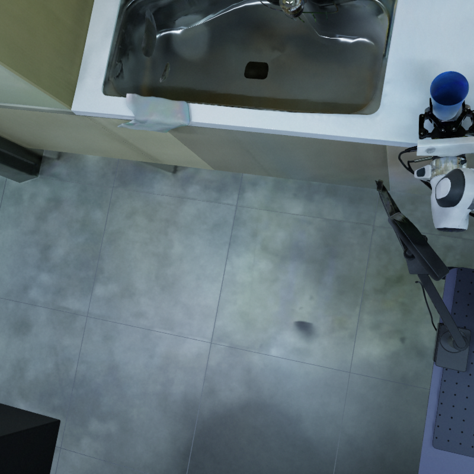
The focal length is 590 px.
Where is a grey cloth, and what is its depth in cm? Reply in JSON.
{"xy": [146, 110], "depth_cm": 179.6}
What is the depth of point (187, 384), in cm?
253.7
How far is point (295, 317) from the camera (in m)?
2.446
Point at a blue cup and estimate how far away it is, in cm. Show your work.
Position in the image: (448, 86)
Opposite edges: (430, 85), (462, 103)
Span in the image = √((462 - 430)² + (103 - 85)²) = 37 px
Actual span ≈ 8.6 cm
Depth = focal length × actual span / span in the image = 590 × 8.6 / 37 = 137.1 cm
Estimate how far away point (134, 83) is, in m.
2.012
